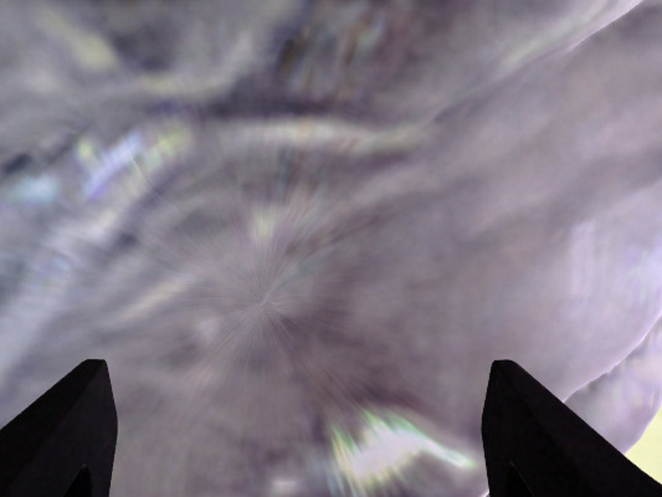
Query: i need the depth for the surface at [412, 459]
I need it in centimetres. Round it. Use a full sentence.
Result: From the viewpoint of this photo, the surface at [412, 459] is 16 cm away.
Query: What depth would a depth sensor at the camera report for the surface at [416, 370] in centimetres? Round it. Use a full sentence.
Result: From the lens, the surface at [416, 370] is about 15 cm away.
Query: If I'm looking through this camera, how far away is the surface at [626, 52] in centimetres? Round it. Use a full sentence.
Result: Along the camera's viewing axis, the surface at [626, 52] is 15 cm out.
